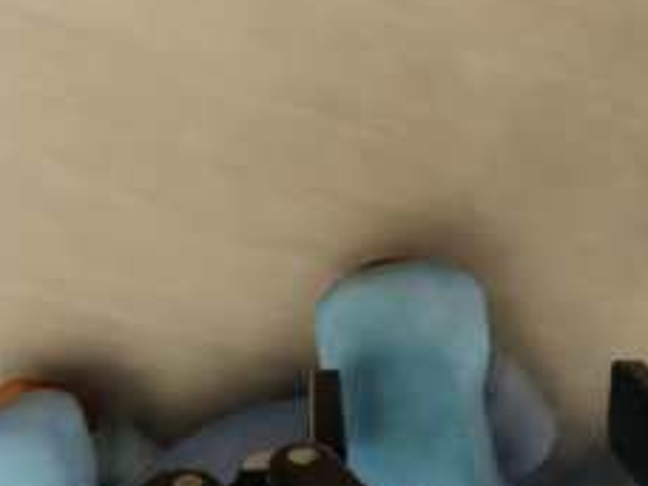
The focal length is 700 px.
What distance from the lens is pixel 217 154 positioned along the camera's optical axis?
0.17m

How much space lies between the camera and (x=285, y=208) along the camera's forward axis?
7.11 inches

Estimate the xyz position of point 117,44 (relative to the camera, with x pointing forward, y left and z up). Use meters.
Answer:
(0.149, 0.045, 0.044)

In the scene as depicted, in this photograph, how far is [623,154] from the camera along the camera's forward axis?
17.5 centimetres

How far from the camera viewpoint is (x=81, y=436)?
0.19 meters

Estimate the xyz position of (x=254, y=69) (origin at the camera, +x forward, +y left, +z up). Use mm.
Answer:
(155, 16, 39)

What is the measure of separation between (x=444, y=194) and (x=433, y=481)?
0.228ft

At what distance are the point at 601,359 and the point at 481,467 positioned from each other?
0.09m

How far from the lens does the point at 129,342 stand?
8.30 inches

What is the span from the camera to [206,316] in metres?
0.20

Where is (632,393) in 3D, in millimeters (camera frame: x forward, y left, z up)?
(151, -64, -31)

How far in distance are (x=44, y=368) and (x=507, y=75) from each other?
161 mm

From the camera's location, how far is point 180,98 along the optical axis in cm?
15.8

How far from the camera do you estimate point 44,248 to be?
0.18 meters

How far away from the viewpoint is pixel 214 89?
0.16m
